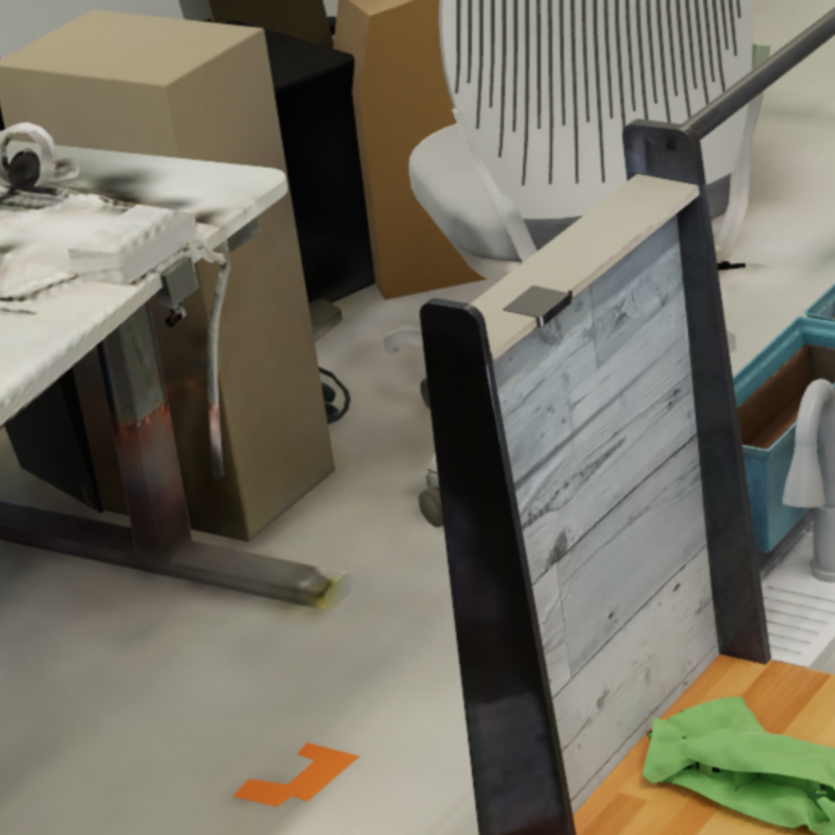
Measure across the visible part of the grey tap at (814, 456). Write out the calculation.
Real size ≈ 11.6 cm
Opposite edges: (814, 381), (814, 507)
Size in the image = 507 - 381 = 126 px
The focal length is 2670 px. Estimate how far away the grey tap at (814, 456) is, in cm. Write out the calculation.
Depth = focal length · real size / size in the image = 2670 · 11.6 / 126 = 245.8 cm
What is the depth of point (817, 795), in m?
2.194
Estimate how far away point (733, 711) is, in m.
2.326
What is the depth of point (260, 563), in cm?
373.4
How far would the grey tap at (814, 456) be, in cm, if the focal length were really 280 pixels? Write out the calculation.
Depth = focal length · real size / size in the image = 280 · 11.6 / 126 = 25.8 cm
